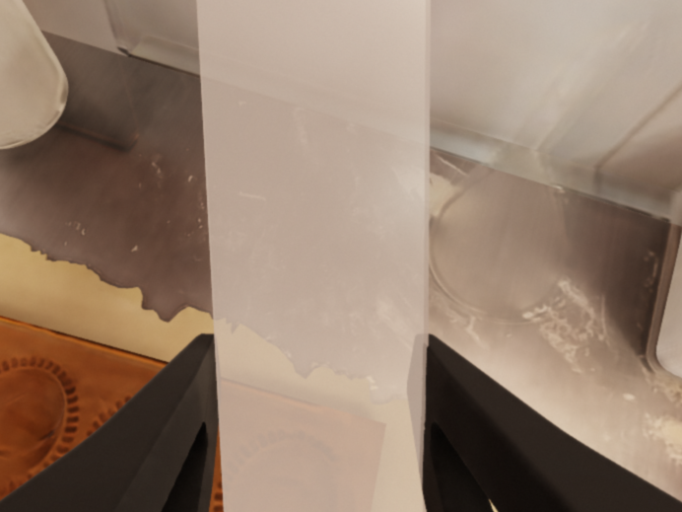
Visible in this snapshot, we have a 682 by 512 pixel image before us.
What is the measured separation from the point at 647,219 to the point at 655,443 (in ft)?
0.41

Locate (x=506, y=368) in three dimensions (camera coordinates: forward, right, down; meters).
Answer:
(0.254, 0.084, 0.058)

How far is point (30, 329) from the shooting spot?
217mm

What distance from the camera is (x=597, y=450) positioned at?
0.24m

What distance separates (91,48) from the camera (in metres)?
0.32

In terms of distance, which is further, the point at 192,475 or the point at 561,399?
the point at 561,399

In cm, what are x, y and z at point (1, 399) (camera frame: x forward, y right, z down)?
(20.9, -16.3, 6.8)

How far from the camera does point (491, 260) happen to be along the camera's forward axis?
27.8 cm

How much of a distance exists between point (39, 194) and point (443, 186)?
0.818 ft

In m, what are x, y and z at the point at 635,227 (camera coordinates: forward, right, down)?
(0.293, 0.169, -0.017)

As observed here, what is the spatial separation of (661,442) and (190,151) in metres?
0.30

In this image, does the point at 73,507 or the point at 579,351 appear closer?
the point at 73,507

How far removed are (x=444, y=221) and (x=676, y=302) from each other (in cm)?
12.0

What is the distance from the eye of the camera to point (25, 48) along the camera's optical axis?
0.798ft

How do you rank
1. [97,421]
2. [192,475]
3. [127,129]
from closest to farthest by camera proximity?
1. [192,475]
2. [97,421]
3. [127,129]

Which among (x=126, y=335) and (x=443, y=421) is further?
(x=126, y=335)

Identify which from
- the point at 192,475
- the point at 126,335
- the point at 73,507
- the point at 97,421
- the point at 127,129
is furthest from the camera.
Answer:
the point at 127,129

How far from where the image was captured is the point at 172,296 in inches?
10.03

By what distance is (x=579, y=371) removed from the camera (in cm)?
25.7

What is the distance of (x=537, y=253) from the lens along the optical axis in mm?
282

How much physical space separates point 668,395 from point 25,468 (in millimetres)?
310

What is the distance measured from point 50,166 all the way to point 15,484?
0.609 ft

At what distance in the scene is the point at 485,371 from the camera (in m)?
0.25
